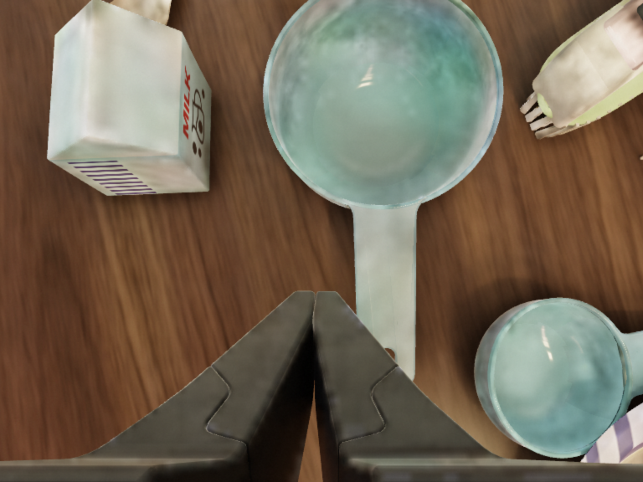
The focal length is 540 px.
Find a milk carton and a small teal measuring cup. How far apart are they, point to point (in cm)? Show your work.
Milk carton: pixel (115, 64), depth ~ 19.0 cm
Small teal measuring cup: pixel (564, 402), depth ~ 23.3 cm
Difference in the image plane ~ 21.9 cm
Depth difference = 23.3 - 19.0 = 4.3 cm
Total distance = sqrt(difference in the image plane**2 + depth difference**2) = sqrt(21.9**2 + 4.3**2) = 22.3 cm
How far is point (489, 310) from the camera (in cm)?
24.6
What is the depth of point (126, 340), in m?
0.244
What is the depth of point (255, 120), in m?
0.261
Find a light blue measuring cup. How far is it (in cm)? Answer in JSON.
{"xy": [424, 123], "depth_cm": 25.4}
